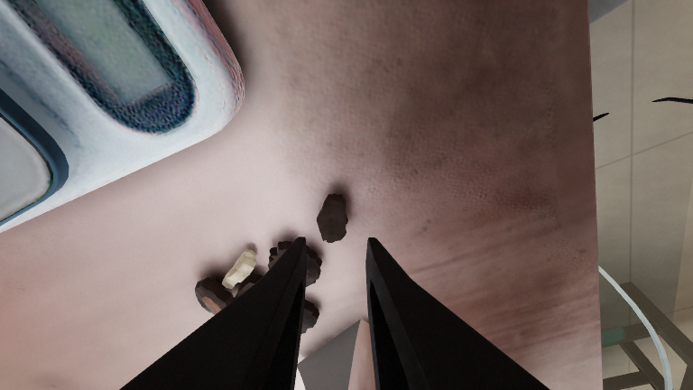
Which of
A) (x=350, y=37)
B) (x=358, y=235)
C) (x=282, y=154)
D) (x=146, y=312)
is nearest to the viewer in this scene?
(x=350, y=37)

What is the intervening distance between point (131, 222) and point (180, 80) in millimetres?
80

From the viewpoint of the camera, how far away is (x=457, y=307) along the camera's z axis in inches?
6.90

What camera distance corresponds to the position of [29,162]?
3.42 inches

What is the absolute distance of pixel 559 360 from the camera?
0.687ft

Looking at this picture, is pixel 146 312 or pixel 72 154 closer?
pixel 72 154

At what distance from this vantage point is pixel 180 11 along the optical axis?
0.264 ft

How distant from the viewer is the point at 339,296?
0.168m

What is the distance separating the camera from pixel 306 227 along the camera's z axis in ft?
0.462

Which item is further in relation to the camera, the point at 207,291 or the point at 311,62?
the point at 207,291

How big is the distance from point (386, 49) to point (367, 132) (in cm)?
2.9

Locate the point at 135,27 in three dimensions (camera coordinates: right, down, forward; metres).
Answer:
(-0.055, -0.044, 0.082)

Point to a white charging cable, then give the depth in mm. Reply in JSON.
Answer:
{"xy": [649, 326], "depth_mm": 296}

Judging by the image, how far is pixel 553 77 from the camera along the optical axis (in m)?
0.108

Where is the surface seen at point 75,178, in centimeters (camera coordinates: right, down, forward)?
(-9.1, -0.6, 10.6)

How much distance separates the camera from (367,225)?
5.56 inches

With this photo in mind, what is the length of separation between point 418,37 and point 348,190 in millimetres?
61

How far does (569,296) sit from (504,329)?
41 millimetres
